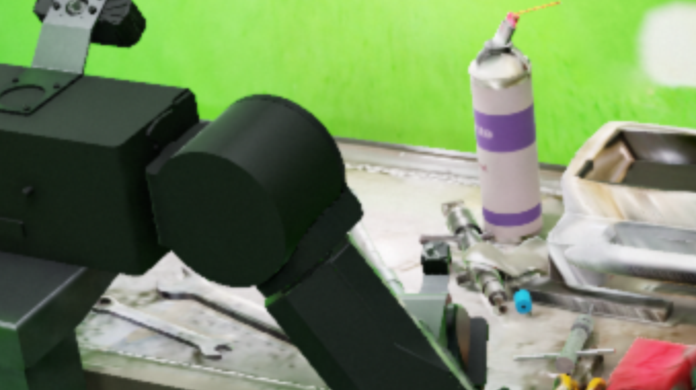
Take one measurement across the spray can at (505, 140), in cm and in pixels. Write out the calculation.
Physical size ≈ 26.0 cm
Edges: (497, 242), (516, 12)
Size in the image = √((516 - 497)² + (242 - 12)²) = 231 px
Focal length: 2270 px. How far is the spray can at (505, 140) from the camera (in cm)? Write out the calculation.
Distance from the camera = focal length × physical size / size in the image = 2270 × 26.0 / 231 = 255.5 cm
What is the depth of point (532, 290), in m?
2.371
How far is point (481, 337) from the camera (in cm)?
213.2
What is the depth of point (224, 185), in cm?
172.6
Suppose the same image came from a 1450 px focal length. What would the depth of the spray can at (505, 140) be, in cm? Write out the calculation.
Distance from the camera = focal length × physical size / size in the image = 1450 × 26.0 / 231 = 163.2 cm
